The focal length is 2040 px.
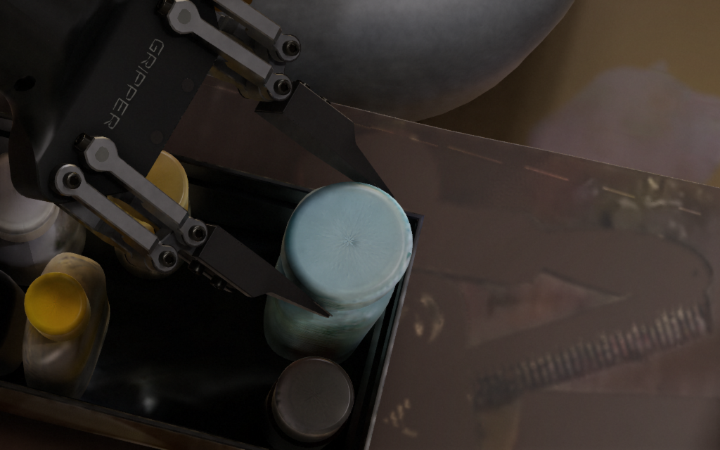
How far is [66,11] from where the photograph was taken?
626 millimetres

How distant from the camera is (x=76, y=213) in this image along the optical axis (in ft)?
2.205

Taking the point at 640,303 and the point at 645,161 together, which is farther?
the point at 645,161

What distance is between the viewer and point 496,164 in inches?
35.16

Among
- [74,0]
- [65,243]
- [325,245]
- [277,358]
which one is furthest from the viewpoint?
[277,358]

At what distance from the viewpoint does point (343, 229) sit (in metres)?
0.702

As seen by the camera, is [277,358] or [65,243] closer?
[65,243]

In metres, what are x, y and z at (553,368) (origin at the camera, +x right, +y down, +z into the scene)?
(0.083, 0.061, 0.878)

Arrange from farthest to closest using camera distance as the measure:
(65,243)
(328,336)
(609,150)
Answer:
(609,150) > (65,243) > (328,336)

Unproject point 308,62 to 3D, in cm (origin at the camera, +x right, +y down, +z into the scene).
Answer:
(-3.8, -12.1, 151.6)

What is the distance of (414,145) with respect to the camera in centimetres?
89.1

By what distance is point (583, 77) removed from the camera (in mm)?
1780

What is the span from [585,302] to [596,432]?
5.6 cm

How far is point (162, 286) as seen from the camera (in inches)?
34.13

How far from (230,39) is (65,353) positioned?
16.1 centimetres

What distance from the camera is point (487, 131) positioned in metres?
1.763

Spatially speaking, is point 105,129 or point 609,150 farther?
point 609,150

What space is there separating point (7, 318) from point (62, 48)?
0.177 m

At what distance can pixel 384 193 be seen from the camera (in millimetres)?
707

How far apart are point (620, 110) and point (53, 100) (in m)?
1.186

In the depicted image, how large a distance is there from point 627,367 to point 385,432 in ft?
0.357

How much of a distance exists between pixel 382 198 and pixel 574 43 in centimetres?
110.5

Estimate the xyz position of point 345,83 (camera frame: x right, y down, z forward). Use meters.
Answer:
(-0.011, -0.107, 1.537)
